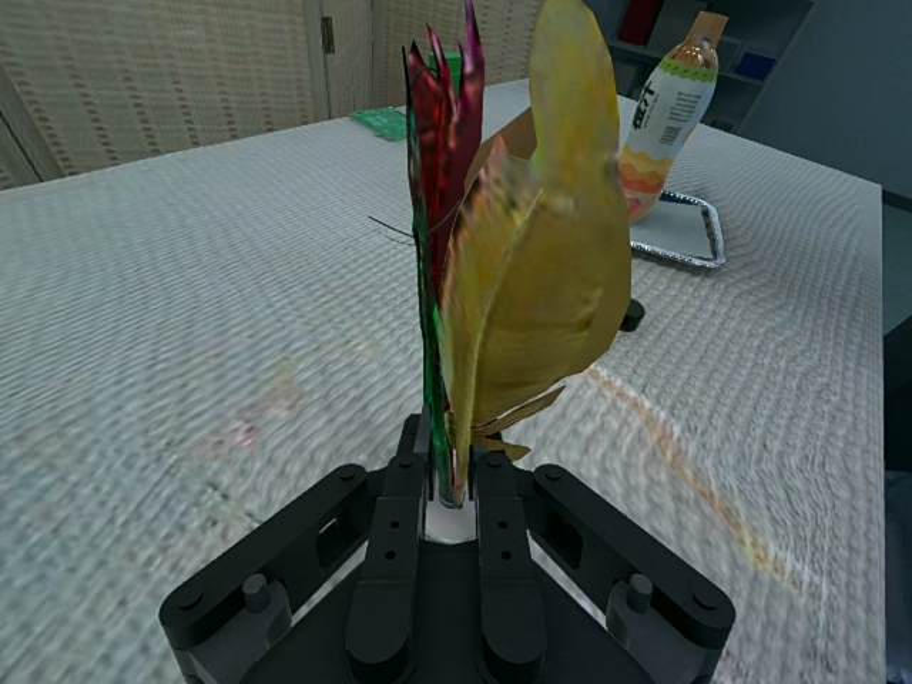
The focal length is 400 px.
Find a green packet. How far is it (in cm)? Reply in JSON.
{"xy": [381, 118], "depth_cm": 63.5}
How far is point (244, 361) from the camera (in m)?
0.289
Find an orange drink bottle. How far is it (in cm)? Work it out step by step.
Location: (666, 99)
Endpoints: (638, 99), (695, 128)
Span in the image = √((695 - 638)² + (128 - 99)²) = 64 px
Actual span ≈ 6.8 cm
Depth = focal length × actual span / span in the image = 400 × 6.8 / 64 = 42.5 cm
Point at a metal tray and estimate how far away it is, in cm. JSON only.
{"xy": [710, 210], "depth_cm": 54.3}
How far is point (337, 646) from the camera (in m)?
0.082
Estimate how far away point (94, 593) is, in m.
0.188
